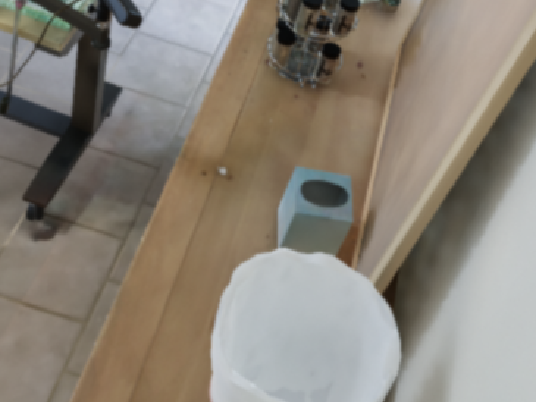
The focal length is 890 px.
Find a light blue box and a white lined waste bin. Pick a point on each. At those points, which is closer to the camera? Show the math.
Light blue box: at (314, 229), depth ≈ 164.0 cm
White lined waste bin: at (268, 385), depth ≈ 145.4 cm
Comparison: 145.4 < 164.0
Answer: white lined waste bin
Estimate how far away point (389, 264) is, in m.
1.400
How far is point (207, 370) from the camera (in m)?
1.486
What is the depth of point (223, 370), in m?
1.141
